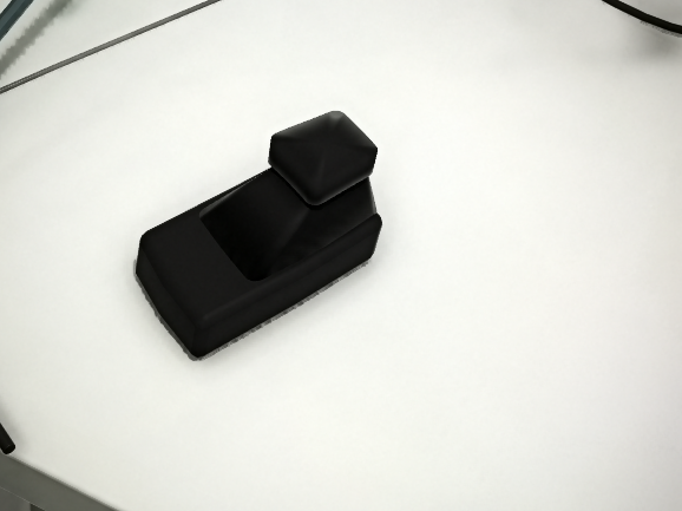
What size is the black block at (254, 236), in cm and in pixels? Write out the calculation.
Real size: about 12.1 cm
Edge pixels: (152, 300), (373, 164)
Size in the image = sqrt((373 - 152)^2 + (300 - 164)^2) = 259 px
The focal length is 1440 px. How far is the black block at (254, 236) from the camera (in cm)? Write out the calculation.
Depth = focal length * real size / size in the image = 1440 * 12.1 / 259 = 67.3 cm
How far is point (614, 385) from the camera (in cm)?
66.0
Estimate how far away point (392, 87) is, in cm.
77.9
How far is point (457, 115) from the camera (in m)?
0.768
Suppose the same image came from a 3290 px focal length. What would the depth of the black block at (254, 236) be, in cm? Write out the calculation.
Depth = focal length * real size / size in the image = 3290 * 12.1 / 259 = 153.7 cm
